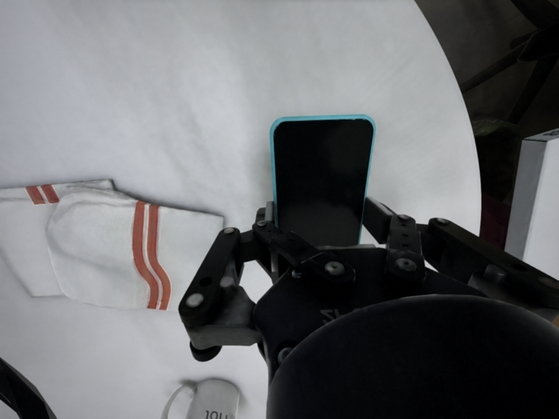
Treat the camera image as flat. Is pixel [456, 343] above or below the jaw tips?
Pixel [456, 343] appears below the jaw tips in the camera image.
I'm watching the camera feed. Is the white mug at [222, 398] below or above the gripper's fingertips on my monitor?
In the picture, the white mug at [222, 398] is below the gripper's fingertips.
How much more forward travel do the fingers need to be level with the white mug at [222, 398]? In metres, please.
The white mug at [222, 398]: 0.028 metres.
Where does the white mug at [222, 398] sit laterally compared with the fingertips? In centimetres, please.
12.4 centimetres to the left, approximately.
